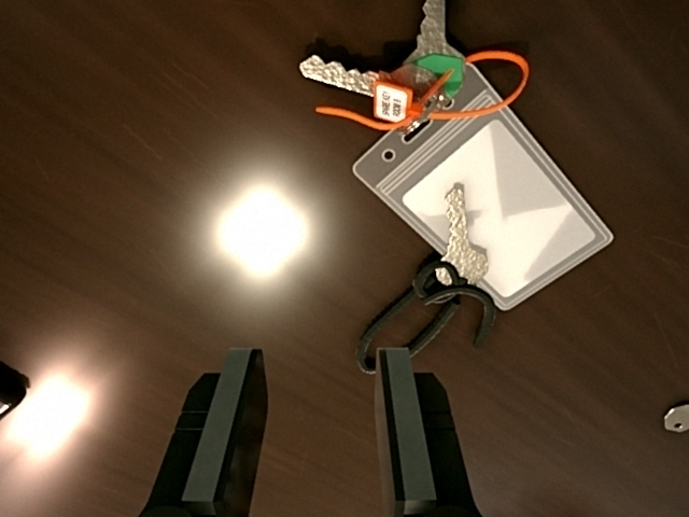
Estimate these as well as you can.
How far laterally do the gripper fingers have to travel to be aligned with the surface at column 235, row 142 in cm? Left 4.0 cm.
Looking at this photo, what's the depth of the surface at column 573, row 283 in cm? 24.5 cm.
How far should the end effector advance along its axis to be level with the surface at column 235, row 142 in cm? 12.3 cm.
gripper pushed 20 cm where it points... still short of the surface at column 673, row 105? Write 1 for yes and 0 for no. 0
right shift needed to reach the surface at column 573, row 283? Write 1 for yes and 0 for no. 1
